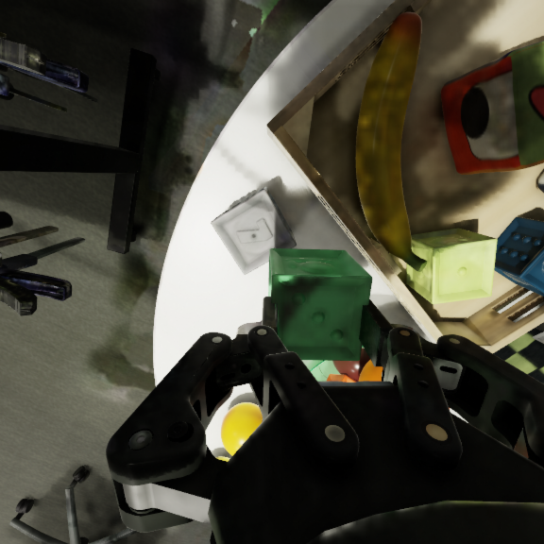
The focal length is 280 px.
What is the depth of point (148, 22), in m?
0.84
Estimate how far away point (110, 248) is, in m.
0.94
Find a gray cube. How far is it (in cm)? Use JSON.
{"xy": [247, 249], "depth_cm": 24.9}
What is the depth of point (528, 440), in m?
0.08
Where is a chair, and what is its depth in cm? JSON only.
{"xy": [82, 476], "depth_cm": 137.3}
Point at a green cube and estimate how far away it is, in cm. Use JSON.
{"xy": [319, 303], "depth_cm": 15.9}
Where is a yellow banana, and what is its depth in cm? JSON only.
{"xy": [392, 214], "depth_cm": 24.6}
